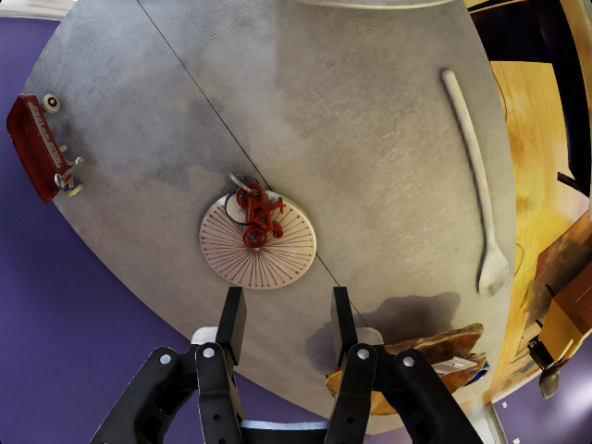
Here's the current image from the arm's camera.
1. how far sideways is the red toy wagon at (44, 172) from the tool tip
Left by 234 mm.
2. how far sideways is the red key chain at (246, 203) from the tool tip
Left by 33 mm.
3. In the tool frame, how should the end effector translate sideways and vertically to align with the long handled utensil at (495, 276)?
Right by 264 mm, down by 84 mm.
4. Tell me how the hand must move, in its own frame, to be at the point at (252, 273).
Left by 36 mm, down by 53 mm, forward by 80 mm.
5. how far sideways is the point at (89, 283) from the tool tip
Left by 247 mm.
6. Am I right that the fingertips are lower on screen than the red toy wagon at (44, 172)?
Yes.
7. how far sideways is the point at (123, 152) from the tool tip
Left by 144 mm.
